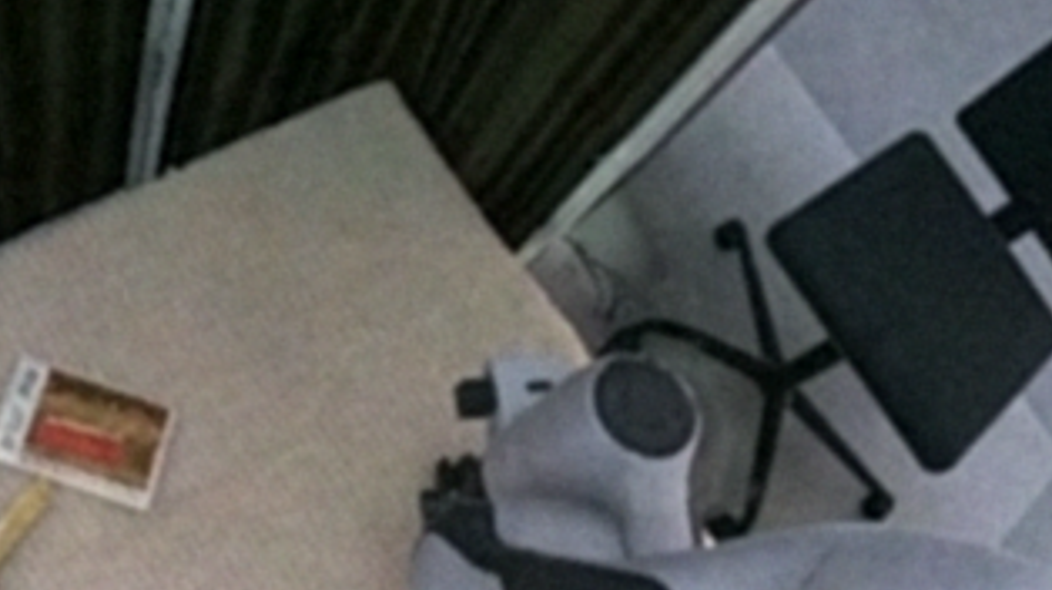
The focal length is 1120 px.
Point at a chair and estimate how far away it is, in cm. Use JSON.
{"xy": [946, 326], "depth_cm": 162.5}
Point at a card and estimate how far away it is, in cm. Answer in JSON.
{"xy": [68, 414], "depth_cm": 82.3}
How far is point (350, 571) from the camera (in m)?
0.891
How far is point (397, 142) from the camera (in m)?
1.065
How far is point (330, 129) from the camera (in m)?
1.035
